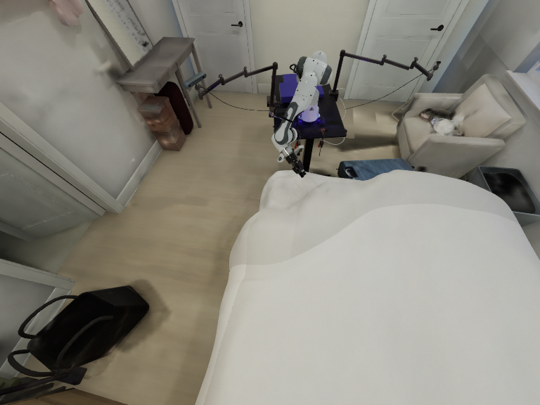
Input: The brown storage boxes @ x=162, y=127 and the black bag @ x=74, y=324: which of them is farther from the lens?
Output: The brown storage boxes.
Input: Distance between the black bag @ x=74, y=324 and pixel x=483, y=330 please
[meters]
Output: 2.35 metres.
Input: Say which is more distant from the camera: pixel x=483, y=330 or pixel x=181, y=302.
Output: Pixel x=181, y=302.
